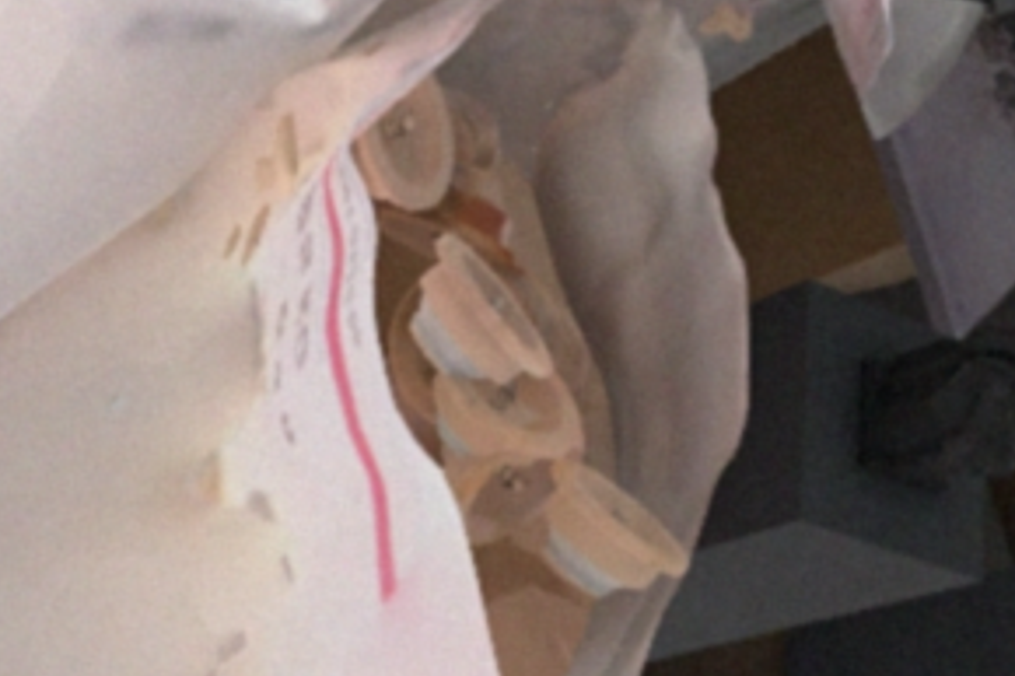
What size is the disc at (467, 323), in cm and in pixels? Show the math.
Real size ~ 6.3 cm
Endpoints: (427, 270), (510, 381)
Size in the image = sqrt((510 - 427)**2 + (381 - 270)**2) = 139 px
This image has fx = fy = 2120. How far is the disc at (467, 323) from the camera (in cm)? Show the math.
Depth = focal length * real size / size in the image = 2120 * 6.3 / 139 = 96.1 cm
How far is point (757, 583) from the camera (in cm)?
123.8
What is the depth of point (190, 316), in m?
0.976
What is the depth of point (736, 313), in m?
1.065
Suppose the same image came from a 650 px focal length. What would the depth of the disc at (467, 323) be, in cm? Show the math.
Depth = focal length * real size / size in the image = 650 * 6.3 / 139 = 29.5 cm
